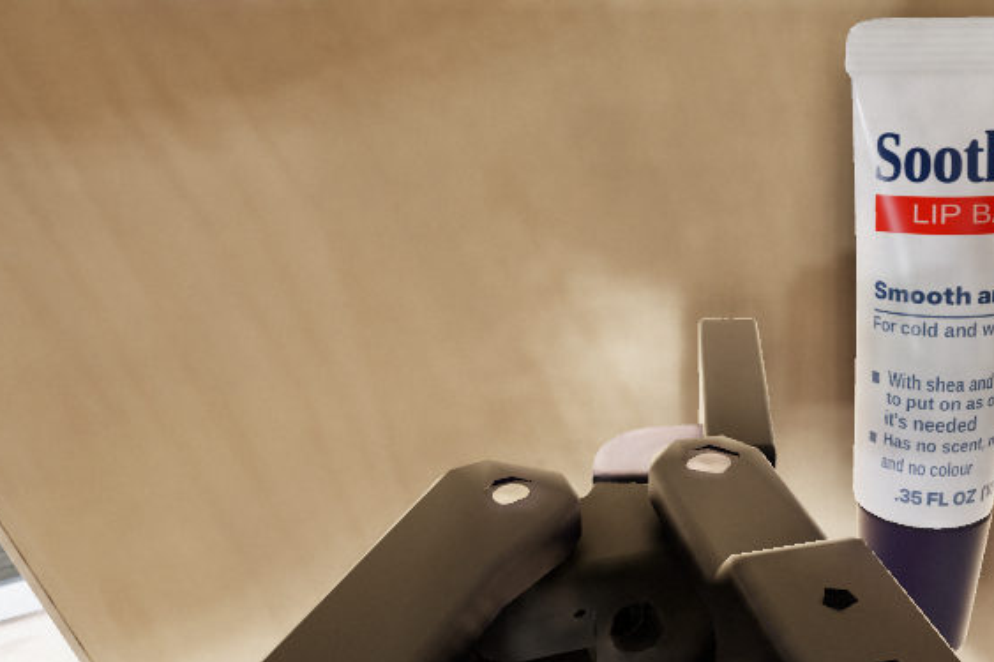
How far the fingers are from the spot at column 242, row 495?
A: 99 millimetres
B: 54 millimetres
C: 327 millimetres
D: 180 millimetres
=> A
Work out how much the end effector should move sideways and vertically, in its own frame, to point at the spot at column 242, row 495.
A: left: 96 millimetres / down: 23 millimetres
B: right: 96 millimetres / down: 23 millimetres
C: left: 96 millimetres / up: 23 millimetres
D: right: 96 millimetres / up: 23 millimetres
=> A
